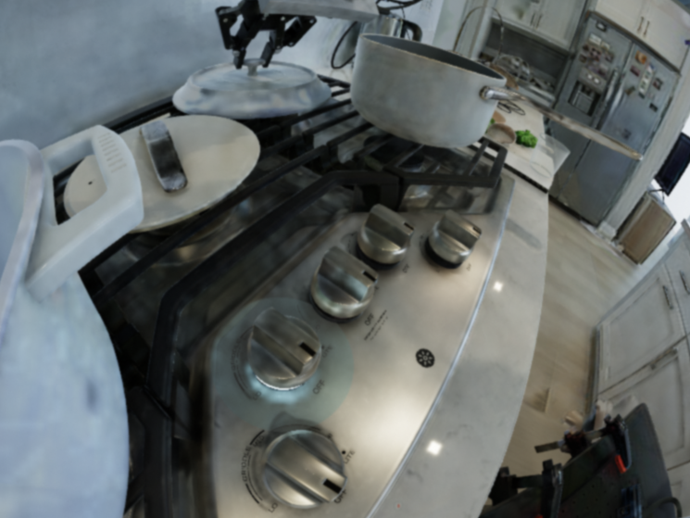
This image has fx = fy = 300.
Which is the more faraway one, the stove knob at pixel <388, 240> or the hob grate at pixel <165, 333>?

the stove knob

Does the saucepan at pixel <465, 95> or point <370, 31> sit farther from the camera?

point <370, 31>

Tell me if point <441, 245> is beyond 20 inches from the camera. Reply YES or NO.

NO

